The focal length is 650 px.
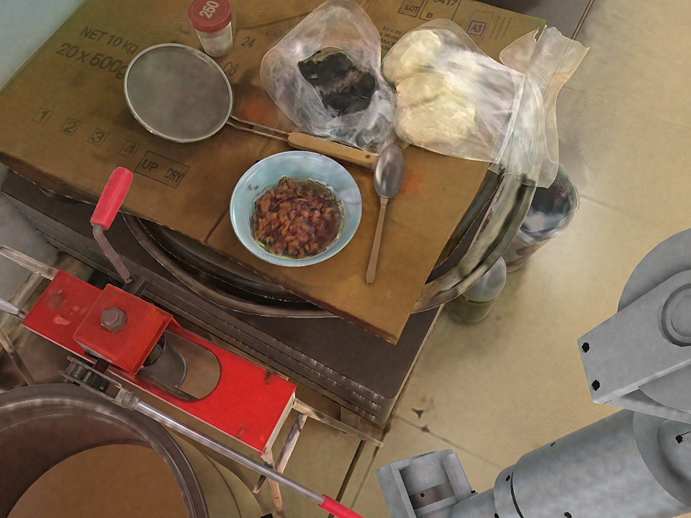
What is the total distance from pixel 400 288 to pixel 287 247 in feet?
0.527

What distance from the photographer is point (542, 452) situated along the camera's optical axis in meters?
0.507

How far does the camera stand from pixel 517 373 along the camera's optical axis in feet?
5.530

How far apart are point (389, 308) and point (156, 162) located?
40.6 centimetres

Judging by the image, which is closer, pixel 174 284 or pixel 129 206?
pixel 129 206

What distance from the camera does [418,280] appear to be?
2.882 feet

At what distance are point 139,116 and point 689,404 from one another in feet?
2.721

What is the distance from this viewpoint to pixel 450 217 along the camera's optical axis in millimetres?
920

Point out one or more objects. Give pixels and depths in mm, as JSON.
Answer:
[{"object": "mesh sieve", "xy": [157, 85], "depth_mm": 980}, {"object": "spoon", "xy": [394, 173], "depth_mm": 944}, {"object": "pale dough", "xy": [463, 107], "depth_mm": 958}, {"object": "red noodle press", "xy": [120, 351], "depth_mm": 653}]

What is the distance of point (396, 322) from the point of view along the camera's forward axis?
0.856 meters

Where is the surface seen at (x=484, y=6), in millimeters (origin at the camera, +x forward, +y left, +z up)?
(1054, -221, 405)

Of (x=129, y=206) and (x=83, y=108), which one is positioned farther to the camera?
(x=83, y=108)

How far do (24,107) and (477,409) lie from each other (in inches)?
48.25

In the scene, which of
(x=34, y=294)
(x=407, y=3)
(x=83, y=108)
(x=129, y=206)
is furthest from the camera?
(x=34, y=294)

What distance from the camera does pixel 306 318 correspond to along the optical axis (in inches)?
38.50

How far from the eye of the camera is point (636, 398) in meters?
0.333

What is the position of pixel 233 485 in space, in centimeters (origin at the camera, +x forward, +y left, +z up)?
(112.0, 19.5, -39.6)

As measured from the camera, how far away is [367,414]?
1092 mm
